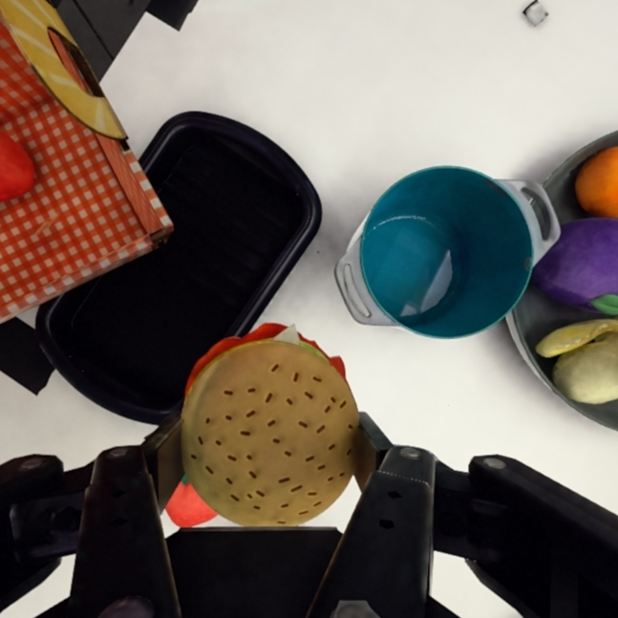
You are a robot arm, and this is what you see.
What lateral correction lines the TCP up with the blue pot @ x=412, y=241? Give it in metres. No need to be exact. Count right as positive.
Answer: +0.12
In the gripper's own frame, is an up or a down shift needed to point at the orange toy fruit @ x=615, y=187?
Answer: up
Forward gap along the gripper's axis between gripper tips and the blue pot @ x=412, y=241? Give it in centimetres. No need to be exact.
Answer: 16
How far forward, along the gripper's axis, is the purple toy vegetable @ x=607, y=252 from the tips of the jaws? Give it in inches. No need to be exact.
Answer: 4
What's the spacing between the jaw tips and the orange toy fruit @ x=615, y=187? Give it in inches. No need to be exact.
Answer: 13
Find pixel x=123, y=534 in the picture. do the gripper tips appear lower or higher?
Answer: higher
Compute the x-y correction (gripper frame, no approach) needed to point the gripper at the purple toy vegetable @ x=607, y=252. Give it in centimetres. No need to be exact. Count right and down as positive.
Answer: +24, -9
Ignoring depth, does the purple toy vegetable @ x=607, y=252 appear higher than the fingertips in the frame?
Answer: yes
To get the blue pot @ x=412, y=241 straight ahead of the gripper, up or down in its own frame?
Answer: up
